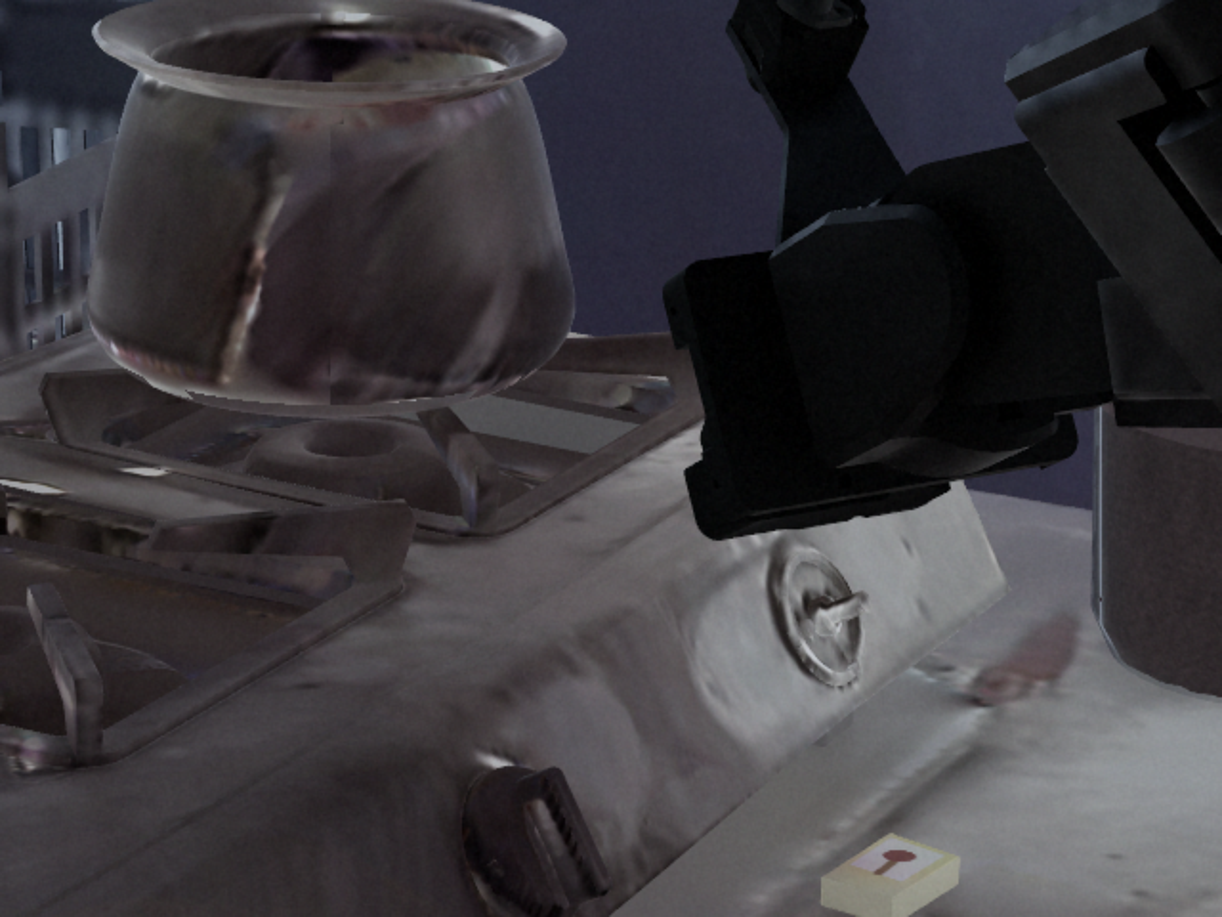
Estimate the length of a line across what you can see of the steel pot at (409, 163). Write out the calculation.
Real size ≈ 16.1 cm
Opposite edges: (103, 209), (557, 209)
Apparent size = 557 − 103 = 454 px
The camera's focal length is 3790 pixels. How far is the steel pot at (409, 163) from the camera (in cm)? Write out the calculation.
Distance = focal length × real size ÷ apparent size = 3790 × 16.1 ÷ 454 = 134.4 cm
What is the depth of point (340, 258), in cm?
130.2
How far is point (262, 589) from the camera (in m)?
1.277
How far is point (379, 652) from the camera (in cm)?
119.5
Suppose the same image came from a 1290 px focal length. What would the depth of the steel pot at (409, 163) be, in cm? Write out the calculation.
Distance = focal length × real size ÷ apparent size = 1290 × 16.1 ÷ 454 = 45.7 cm
